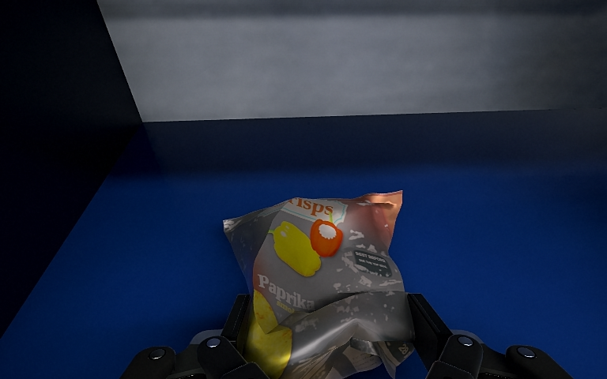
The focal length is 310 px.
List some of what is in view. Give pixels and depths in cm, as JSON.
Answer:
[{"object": "sachet", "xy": [297, 307], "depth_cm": 15.3}]

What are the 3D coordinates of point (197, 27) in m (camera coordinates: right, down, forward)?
(-0.112, -0.171, 0.327)

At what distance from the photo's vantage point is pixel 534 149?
34.7 cm

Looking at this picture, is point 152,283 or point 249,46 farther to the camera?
point 249,46

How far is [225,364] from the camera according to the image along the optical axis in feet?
0.343

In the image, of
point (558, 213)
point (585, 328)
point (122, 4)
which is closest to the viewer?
point (585, 328)

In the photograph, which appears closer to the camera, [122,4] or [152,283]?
[152,283]

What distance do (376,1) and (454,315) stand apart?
30.4cm

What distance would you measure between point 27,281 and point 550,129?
53.9 centimetres

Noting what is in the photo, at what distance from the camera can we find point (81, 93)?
0.275 meters

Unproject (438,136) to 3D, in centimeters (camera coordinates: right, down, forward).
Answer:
(16.0, -6.2, 36.7)

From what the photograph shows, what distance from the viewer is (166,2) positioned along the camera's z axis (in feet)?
1.018

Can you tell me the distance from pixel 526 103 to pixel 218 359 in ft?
1.576

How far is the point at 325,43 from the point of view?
346mm

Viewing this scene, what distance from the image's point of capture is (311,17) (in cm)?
32.8

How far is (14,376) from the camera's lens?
0.571ft

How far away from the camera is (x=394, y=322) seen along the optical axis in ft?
0.473

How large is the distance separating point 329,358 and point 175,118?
350mm
